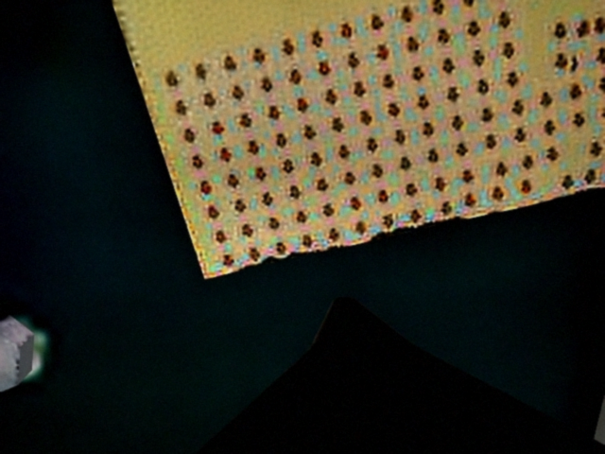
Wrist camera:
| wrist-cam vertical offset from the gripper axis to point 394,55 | 1.9 inches up. |
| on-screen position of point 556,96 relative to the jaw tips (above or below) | Above. |
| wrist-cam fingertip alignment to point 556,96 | 2.4 inches to the right, 1.5 inches up. |
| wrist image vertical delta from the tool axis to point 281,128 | 1.1 inches up. |
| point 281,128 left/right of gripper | Left. |
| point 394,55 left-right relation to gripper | Right. |
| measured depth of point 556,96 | 5.3 inches. |
